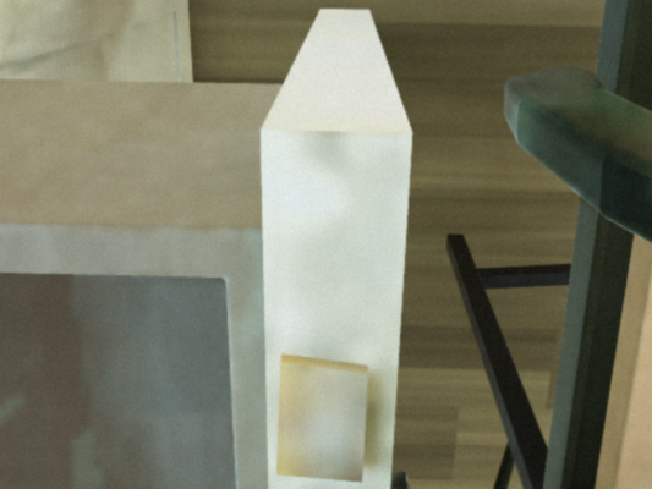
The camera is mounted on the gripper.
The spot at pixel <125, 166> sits 15.9 cm from the camera.
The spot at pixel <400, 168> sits 8.5 cm from the camera.
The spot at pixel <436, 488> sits 122.3 cm from the camera.
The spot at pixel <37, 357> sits 29.2 cm from the camera.
